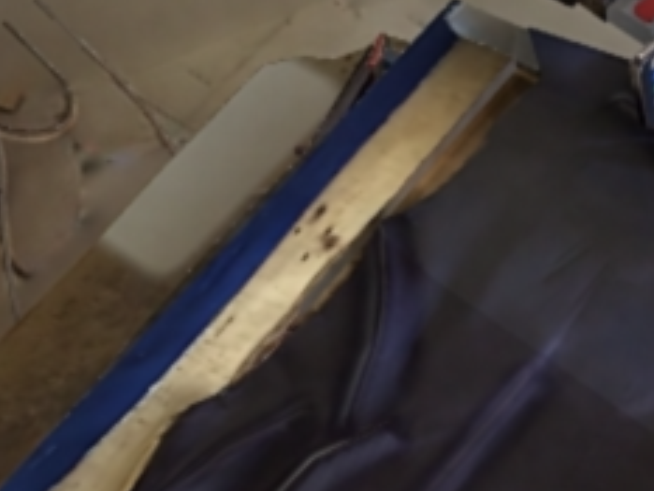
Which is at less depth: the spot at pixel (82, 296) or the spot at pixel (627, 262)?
The spot at pixel (627, 262)
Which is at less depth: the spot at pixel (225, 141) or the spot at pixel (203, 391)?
The spot at pixel (203, 391)
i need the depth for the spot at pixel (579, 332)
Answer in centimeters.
99.0 cm
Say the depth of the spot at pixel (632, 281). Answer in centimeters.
100.1 cm
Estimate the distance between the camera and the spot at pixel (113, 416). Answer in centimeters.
107.8 cm
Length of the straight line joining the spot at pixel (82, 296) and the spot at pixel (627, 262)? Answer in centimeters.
75.4 cm
